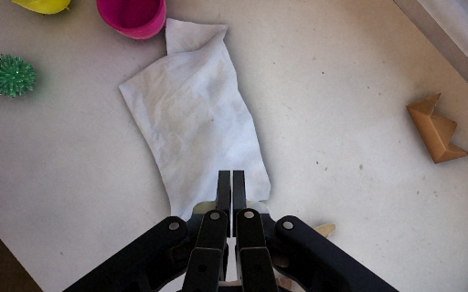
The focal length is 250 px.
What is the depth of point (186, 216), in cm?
20.6
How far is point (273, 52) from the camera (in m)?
0.250
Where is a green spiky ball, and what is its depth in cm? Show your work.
Location: (20, 78)
Endpoints: (18, 57), (18, 95)
Apparent size = 95 - 57 = 38 px
Actual size ≈ 3.6 cm
Distance = focal length · actual size / apparent size = 250 · 3.6 / 38 = 23.7 cm
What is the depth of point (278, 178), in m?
0.245
